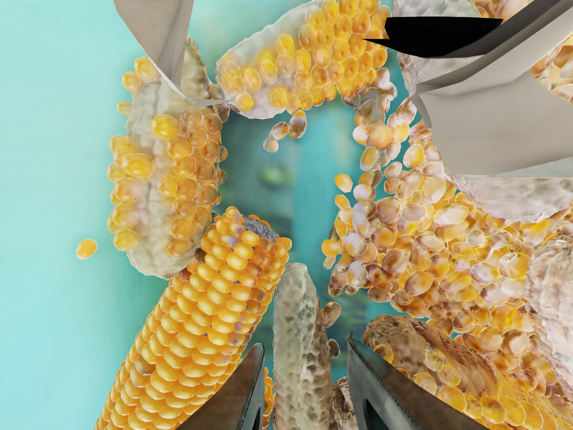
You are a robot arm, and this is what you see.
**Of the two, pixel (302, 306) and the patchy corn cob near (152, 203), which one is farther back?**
pixel (302, 306)

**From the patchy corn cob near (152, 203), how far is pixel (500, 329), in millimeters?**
129 millimeters

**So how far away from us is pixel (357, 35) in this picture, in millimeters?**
72 millimeters

